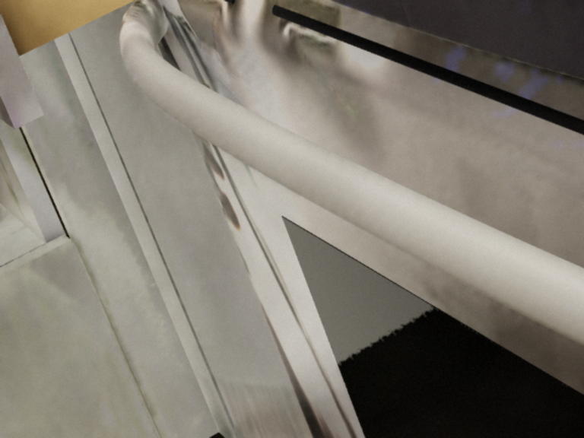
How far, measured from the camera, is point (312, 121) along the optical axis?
0.860m

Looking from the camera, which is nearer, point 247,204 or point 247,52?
point 247,52

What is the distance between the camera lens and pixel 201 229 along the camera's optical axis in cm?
139.6

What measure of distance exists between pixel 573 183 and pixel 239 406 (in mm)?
971

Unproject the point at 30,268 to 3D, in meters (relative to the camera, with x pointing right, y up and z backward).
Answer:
(-0.238, -0.045, -1.577)

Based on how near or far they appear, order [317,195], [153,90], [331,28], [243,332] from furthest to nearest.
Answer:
[243,332]
[153,90]
[331,28]
[317,195]

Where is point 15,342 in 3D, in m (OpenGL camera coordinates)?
(-0.253, -0.113, -1.590)

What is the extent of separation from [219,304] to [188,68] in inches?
19.27

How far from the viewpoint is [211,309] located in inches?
59.12

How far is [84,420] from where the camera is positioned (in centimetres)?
164.2

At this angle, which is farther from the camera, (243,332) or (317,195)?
(243,332)

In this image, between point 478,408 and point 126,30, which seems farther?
point 126,30

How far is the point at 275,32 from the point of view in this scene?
0.855 metres

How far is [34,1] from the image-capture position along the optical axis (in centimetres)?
102.2

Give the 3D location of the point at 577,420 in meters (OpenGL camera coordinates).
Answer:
(0.122, -0.086, -0.743)

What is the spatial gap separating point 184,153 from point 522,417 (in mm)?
585

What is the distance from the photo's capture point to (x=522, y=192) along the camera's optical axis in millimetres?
684

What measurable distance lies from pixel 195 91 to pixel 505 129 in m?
0.194

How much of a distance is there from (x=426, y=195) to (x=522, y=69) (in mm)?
121

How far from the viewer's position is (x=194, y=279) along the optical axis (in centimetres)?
150.2

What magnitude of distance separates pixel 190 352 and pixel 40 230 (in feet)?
0.607

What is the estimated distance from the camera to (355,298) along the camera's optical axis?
3.057ft

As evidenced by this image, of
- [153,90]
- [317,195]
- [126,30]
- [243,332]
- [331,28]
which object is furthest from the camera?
[243,332]
